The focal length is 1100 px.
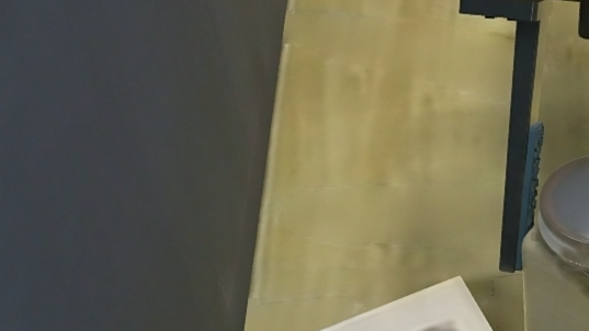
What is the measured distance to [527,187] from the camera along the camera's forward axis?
384 mm

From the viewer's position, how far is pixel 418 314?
403 millimetres

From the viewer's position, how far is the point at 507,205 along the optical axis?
15.26 inches

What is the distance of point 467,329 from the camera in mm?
394

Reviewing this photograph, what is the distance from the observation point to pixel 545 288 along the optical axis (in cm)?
38.4

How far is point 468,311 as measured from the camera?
0.399m

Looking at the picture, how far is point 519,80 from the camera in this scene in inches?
14.87

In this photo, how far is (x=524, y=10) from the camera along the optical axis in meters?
0.364

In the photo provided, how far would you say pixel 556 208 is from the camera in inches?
14.33
